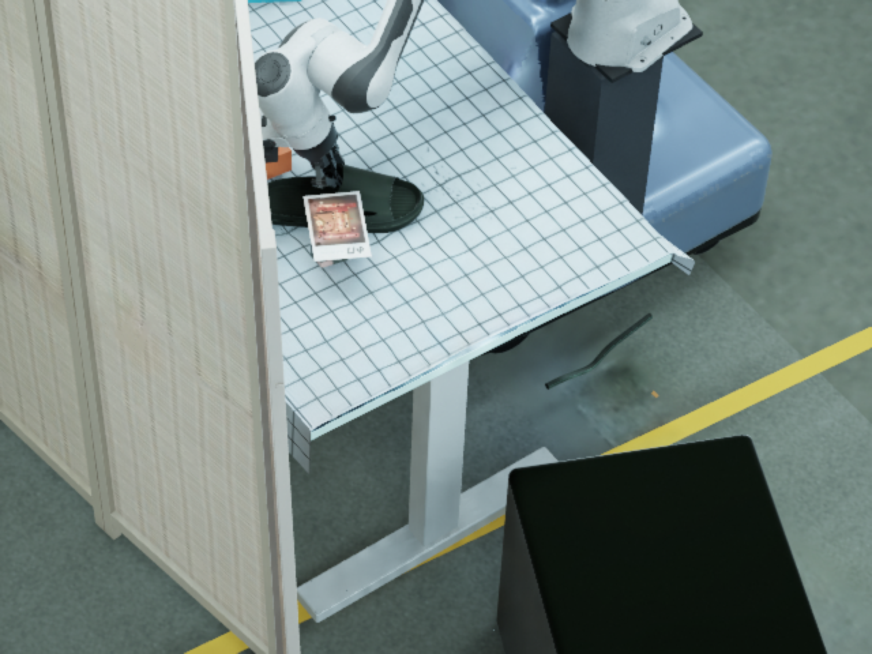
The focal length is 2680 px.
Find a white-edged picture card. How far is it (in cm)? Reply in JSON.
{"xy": [344, 230], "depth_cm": 423.6}
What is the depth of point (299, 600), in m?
4.779
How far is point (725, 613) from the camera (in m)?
4.257
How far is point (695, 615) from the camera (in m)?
4.254
